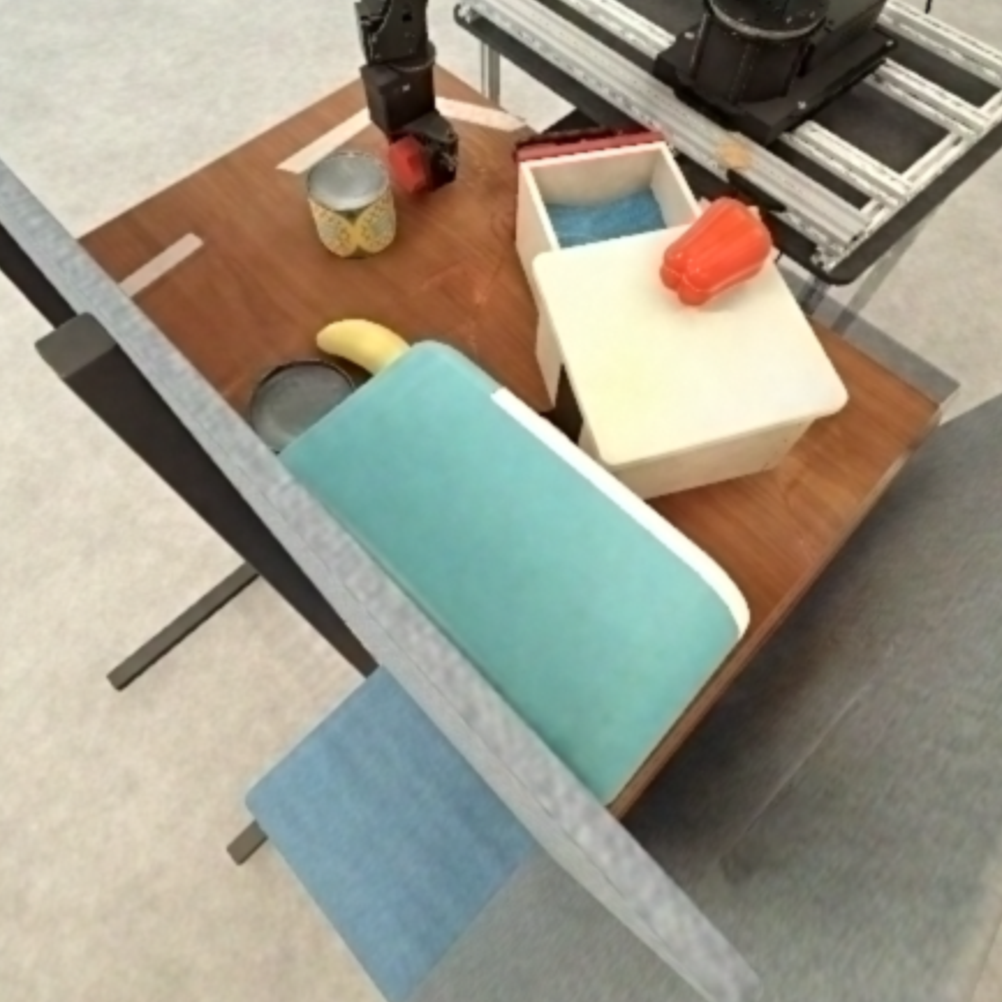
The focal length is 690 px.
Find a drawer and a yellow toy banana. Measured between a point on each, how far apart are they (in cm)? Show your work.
Drawer: at (549, 174), depth ≈ 51.2 cm
Yellow toy banana: at (369, 355), depth ≈ 49.6 cm
Offset across the image ≈ 18.8 cm
Depth offset = 51.2 - 49.6 = 1.6 cm
Distance = √(offset across the image² + depth offset²) = √(18.8² + 1.6²) = 18.9 cm
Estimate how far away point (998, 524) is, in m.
0.399
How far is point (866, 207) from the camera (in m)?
0.616
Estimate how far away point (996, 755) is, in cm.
28.7
